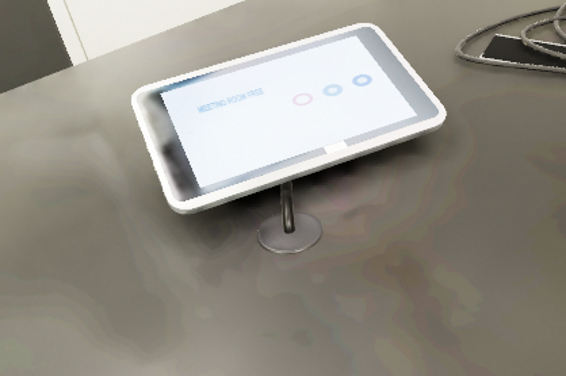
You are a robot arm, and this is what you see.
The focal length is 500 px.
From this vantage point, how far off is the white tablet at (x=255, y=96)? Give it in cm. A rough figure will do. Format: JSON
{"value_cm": 48}
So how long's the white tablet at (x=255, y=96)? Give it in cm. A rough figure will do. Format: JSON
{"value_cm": 27}
